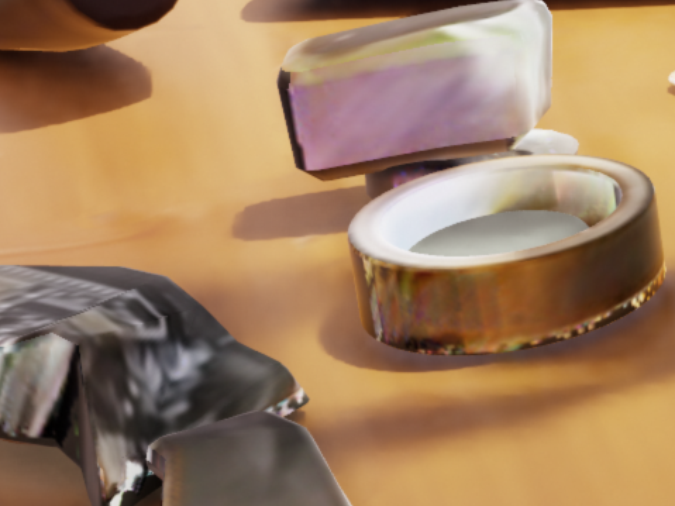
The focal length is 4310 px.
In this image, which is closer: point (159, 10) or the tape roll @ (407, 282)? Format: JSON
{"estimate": "tape roll @ (407, 282)"}

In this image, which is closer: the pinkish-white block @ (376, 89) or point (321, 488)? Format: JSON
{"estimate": "point (321, 488)"}

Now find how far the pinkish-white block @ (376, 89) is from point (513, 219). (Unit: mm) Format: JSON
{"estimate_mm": 41}

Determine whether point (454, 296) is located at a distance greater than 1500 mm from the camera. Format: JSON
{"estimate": false}

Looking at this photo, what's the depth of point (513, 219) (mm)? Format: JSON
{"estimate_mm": 650}

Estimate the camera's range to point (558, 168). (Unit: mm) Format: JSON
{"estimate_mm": 656}

